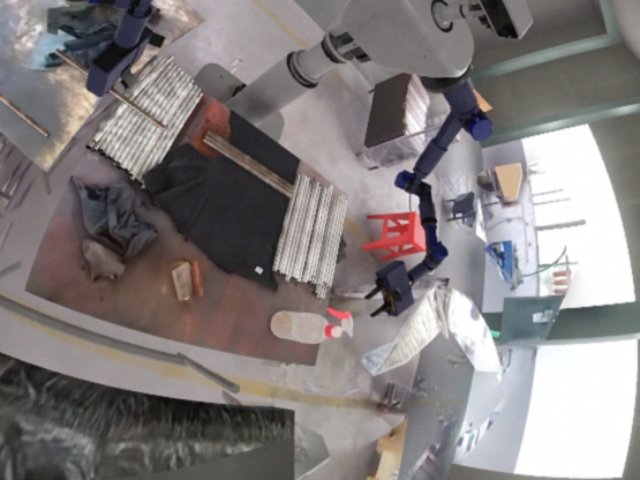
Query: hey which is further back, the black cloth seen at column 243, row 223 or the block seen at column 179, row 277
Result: The black cloth
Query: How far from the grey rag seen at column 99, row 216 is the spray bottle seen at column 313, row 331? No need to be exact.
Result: 24 inches
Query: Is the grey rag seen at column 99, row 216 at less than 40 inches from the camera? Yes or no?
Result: Yes
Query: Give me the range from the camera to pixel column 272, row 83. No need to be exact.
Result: 39 inches
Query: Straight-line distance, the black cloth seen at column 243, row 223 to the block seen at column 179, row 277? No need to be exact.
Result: 10 inches
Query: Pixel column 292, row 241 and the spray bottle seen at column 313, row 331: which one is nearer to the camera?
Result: The spray bottle seen at column 313, row 331
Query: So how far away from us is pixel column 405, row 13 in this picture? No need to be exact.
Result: 20 inches
